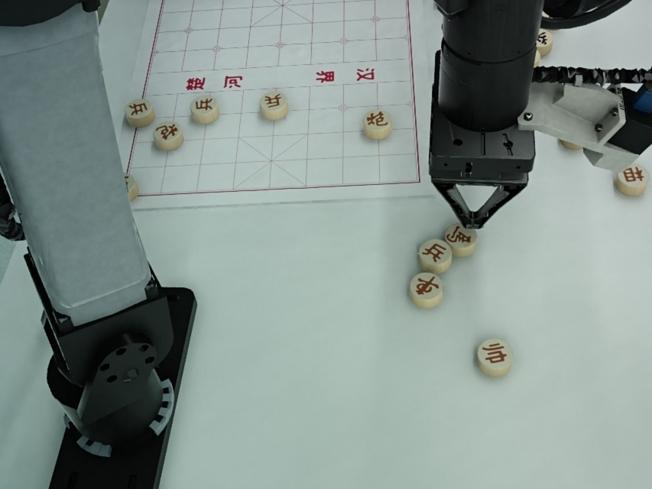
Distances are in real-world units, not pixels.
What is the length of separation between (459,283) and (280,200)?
164 millimetres

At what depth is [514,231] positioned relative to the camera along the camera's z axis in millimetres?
675

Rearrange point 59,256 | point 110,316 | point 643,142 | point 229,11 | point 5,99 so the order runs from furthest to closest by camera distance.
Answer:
point 229,11
point 643,142
point 110,316
point 59,256
point 5,99

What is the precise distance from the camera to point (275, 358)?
2.054ft

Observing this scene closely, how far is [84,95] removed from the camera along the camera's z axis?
1.251 ft

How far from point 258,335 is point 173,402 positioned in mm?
79

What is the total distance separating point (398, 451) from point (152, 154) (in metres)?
0.345

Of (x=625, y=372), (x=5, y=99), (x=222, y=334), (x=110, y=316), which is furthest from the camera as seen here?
(x=222, y=334)

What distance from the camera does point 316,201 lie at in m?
0.712

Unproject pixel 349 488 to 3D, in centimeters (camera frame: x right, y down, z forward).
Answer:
(1.5, 15.8, 56.2)

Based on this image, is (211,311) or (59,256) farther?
(211,311)

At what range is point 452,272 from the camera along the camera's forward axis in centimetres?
65.7

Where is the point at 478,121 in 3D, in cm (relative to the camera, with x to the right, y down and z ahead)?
(9.4, -7.6, 53.6)

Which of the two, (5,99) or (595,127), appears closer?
(5,99)

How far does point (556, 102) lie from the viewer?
55.0 centimetres

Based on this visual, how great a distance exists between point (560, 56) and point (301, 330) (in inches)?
14.24

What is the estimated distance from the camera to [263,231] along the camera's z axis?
69.8 centimetres

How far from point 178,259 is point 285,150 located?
136mm

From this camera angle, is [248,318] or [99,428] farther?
[248,318]

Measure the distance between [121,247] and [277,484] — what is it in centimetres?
20.5

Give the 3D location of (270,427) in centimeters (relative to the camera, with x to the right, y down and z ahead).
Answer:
(-3.8, 12.5, 59.4)

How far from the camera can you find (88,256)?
0.449 meters

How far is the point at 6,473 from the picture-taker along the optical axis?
59.2cm
